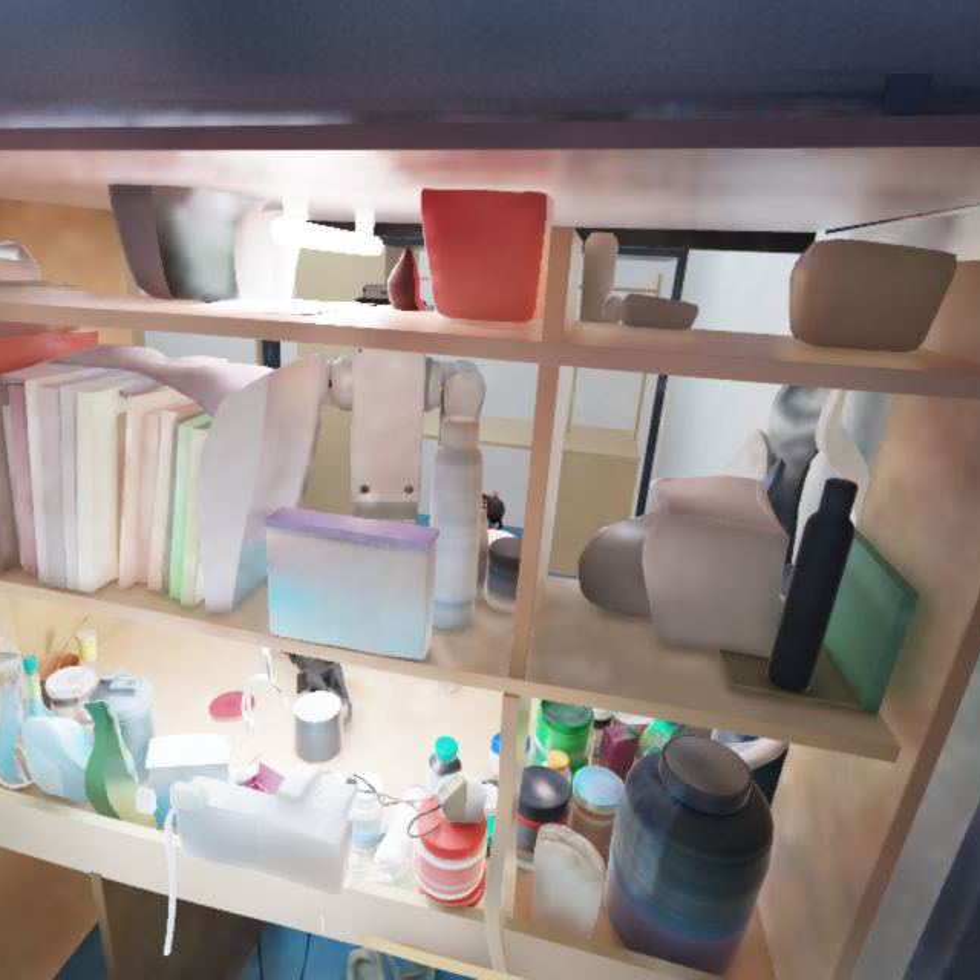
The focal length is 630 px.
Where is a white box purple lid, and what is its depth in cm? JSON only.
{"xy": [357, 590], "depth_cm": 71.0}
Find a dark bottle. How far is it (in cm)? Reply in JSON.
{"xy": [819, 539], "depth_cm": 62.0}
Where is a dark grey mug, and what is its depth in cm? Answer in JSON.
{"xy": [311, 746], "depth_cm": 118.8}
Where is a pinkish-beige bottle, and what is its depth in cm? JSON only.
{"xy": [607, 261], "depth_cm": 75.2}
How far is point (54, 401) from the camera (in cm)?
74.8
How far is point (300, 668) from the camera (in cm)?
133.8
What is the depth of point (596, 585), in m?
0.820
